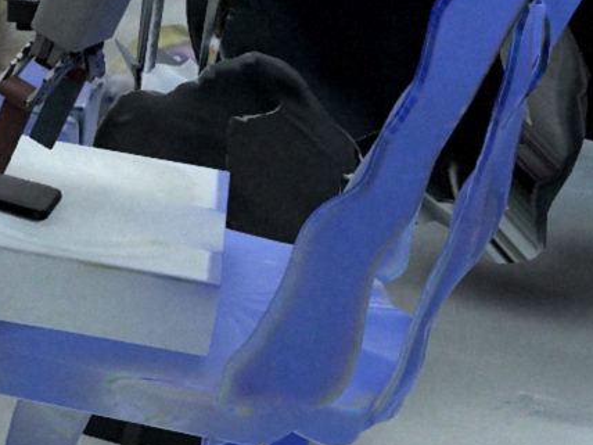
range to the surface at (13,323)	1.26 meters
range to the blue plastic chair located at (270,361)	1.17 meters
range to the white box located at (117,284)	1.19 meters
